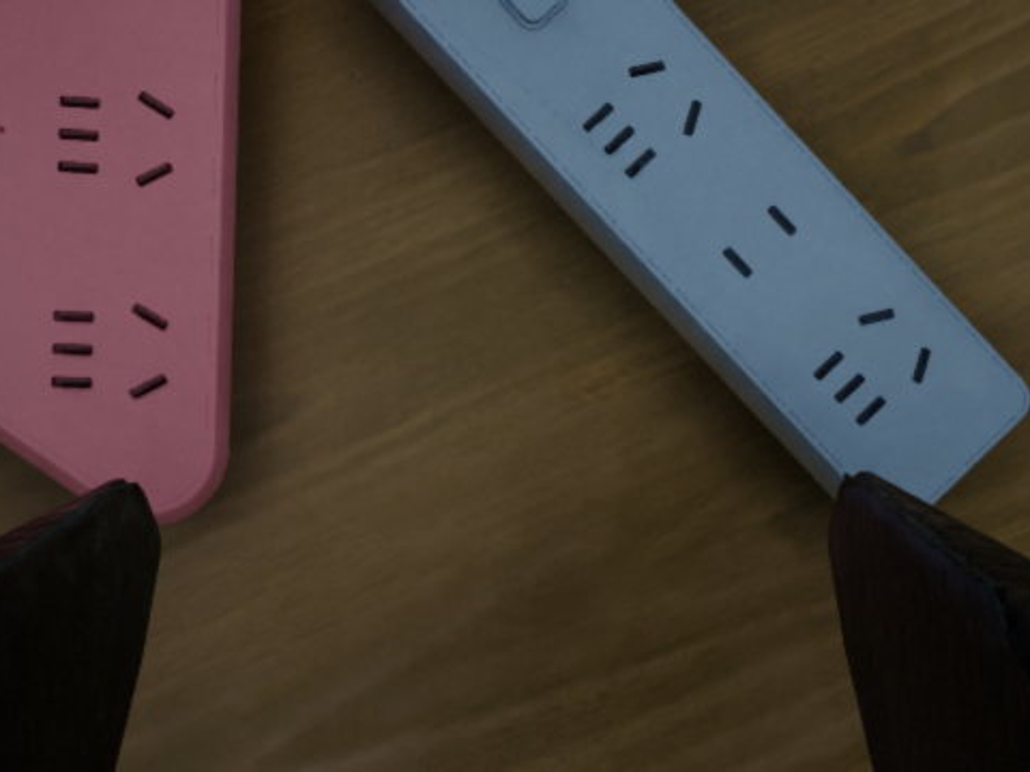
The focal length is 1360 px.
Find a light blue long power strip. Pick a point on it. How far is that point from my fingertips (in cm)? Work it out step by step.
Where the fingertips would meet: at (484, 449), depth ≈ 14.0 cm
Light blue long power strip: at (760, 213), depth ≈ 28.0 cm
Ahead = object depth − fingertip depth = 28.0 − 14.0 = 14.0 cm
Right of the fingertips ≈ 5.1 cm
Down from the fingertips ≈ -4.2 cm
Total distance = √(ahead² + right² + down²) = √(14.0² + 5.1² + (-4.2)²) = 15.5 cm
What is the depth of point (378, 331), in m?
0.304
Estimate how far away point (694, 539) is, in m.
0.307
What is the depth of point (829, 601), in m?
0.309
